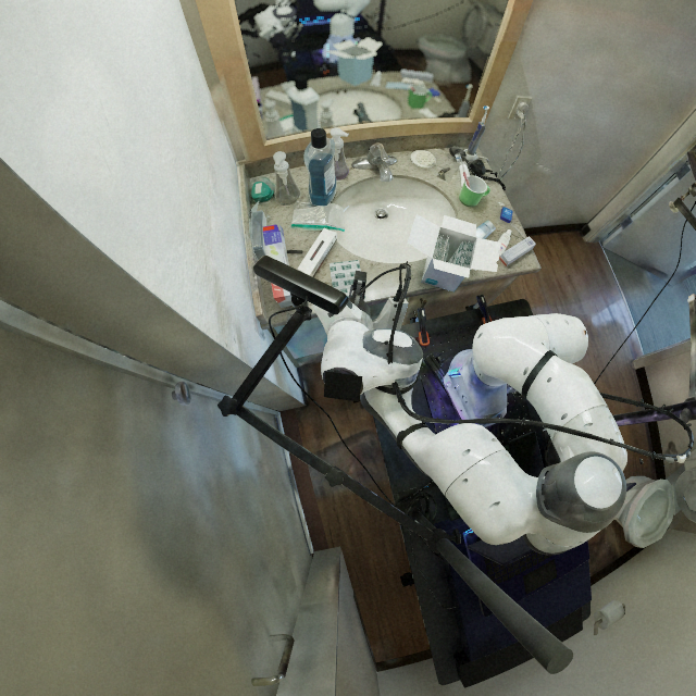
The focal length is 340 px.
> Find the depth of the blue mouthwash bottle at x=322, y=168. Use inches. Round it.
33 in
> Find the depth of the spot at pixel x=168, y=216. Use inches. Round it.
15 in
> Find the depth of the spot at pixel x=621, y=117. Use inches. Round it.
37 in
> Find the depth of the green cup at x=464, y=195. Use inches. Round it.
39 in
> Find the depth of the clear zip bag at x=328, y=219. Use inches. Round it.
40 in
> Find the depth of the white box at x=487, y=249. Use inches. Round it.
32 in
